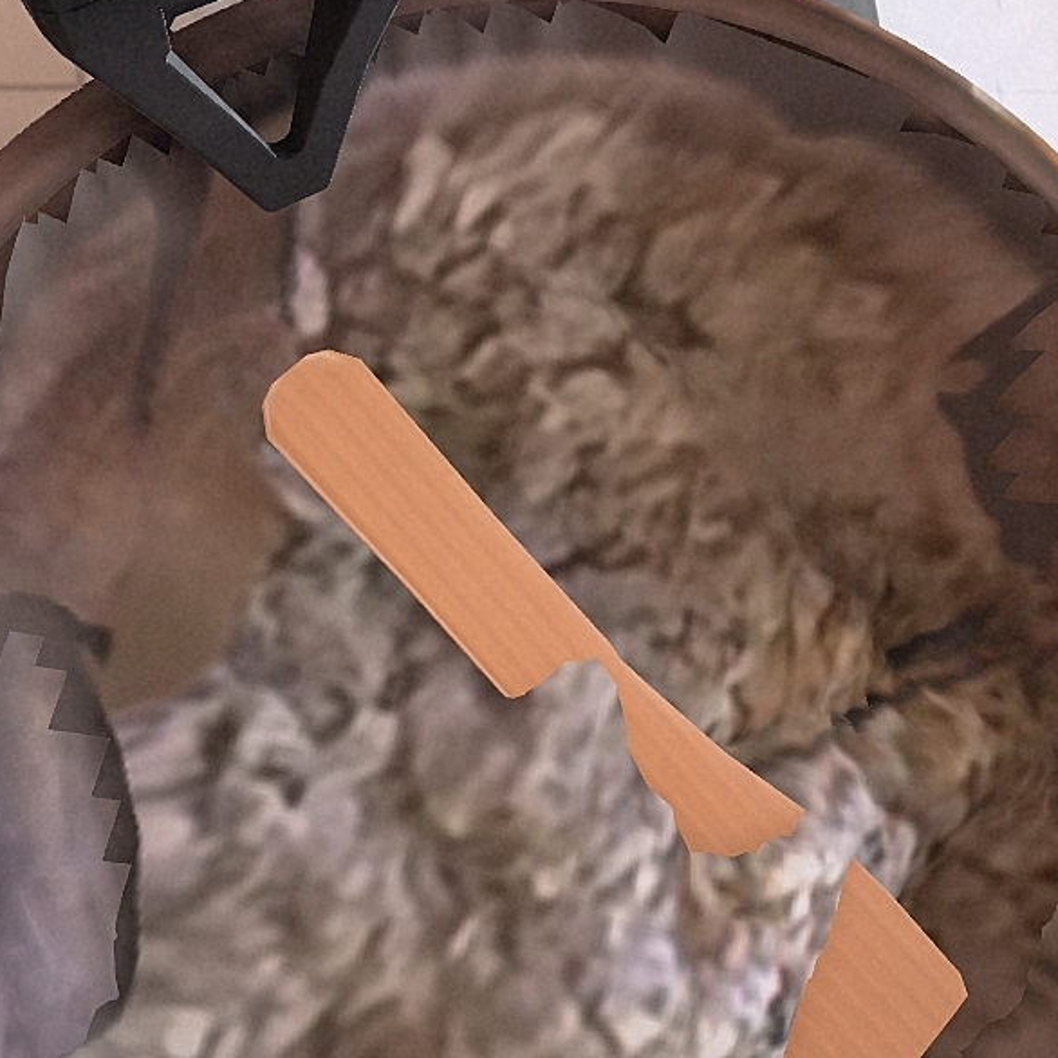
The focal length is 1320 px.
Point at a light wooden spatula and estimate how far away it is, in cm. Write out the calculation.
Position in the image: (358, 470)
Opposite edges: (282, 375), (755, 853)
Size in the image = sqrt((755 - 282)**2 + (853 - 375)**2) = 672 px
Physical size ~ 14.6 cm
Distance from the camera = focal length * physical size / size in the image = 1320 * 14.6 / 672 = 28.7 cm
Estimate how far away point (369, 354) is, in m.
0.31
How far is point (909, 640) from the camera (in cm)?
34.7
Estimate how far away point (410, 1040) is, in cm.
26.7
